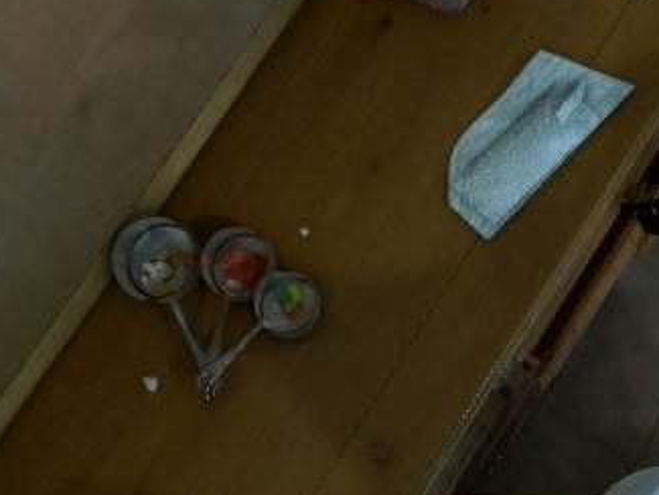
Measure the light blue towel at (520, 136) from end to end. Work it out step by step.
Physical size ≈ 19.7 cm
Edge pixels: (454, 206), (587, 67)
Size in pixels = √((587 − 454)² + (206 − 67)²) = 192 px
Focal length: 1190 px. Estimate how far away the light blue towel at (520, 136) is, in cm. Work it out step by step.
Depth = focal length × physical size ÷ size in pixels = 1190 × 19.7 ÷ 192 = 122.1 cm
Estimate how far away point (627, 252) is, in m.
1.762
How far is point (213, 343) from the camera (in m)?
1.171
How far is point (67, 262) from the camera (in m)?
1.161
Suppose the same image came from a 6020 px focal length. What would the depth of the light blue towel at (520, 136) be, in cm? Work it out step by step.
Depth = focal length × physical size ÷ size in pixels = 6020 × 19.7 ÷ 192 = 617.7 cm
